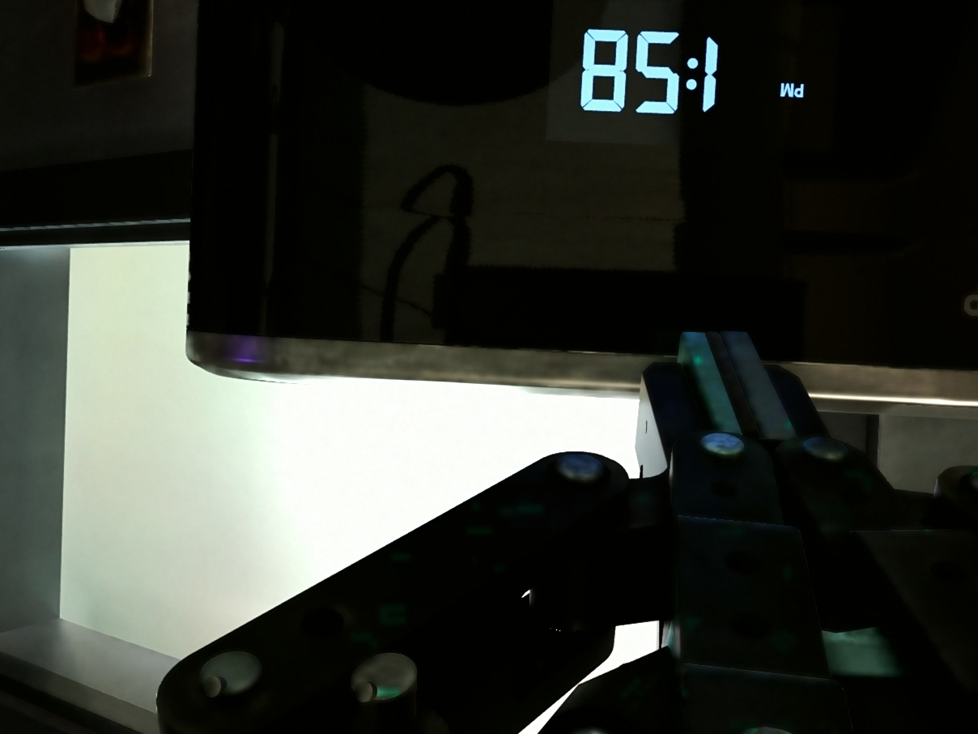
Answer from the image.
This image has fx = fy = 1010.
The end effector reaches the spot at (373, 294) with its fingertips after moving 0.059 m to the left, 0.007 m up and 0.023 m forward.
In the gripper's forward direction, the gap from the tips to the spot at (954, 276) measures 0.022 m.
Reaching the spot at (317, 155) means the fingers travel 0.070 m to the left, 0.031 m up and 0.033 m forward.
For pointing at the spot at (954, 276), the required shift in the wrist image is up.
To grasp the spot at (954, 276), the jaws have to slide right.
